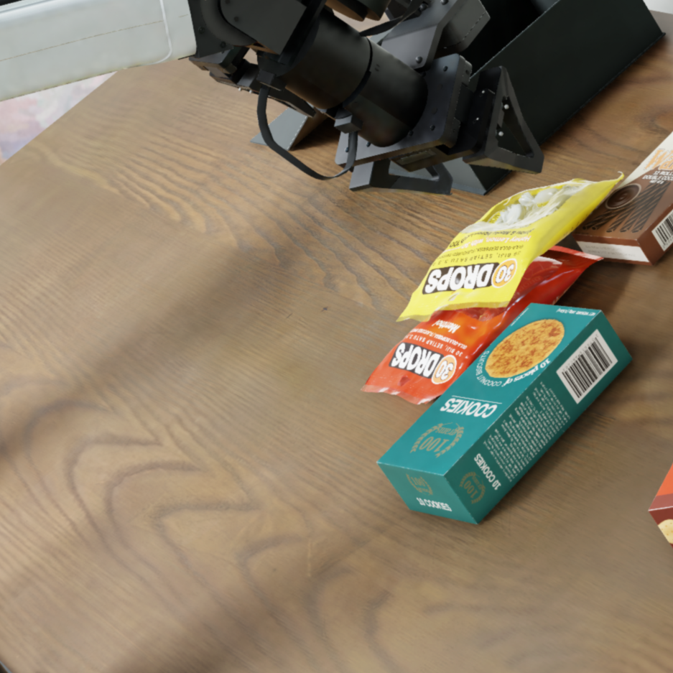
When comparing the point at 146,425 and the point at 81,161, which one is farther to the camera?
the point at 81,161

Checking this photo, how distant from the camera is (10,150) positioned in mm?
3134

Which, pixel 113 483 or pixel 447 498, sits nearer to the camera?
pixel 447 498

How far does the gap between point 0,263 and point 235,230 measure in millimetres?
344

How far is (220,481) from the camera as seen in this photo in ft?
6.704

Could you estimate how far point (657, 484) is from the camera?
1.713 m

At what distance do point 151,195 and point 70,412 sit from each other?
1.149ft

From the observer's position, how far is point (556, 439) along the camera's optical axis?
1820mm

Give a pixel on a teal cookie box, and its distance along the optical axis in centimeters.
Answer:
[548, 376], 181.4 centimeters

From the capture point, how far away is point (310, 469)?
1.981 meters

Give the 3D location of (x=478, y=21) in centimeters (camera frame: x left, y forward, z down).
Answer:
(-9.7, 194.3, -21.4)

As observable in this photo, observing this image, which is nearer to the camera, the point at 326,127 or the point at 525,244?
the point at 525,244

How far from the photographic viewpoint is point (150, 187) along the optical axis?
2.601 m

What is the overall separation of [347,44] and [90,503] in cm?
46.5

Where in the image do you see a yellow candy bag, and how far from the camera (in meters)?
(485, 257), 1.958 meters

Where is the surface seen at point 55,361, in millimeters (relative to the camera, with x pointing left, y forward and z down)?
(235, 2396, 21)

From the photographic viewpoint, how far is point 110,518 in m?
2.096

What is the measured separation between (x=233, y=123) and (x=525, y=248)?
727mm

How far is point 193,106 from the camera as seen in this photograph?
271.2 centimetres
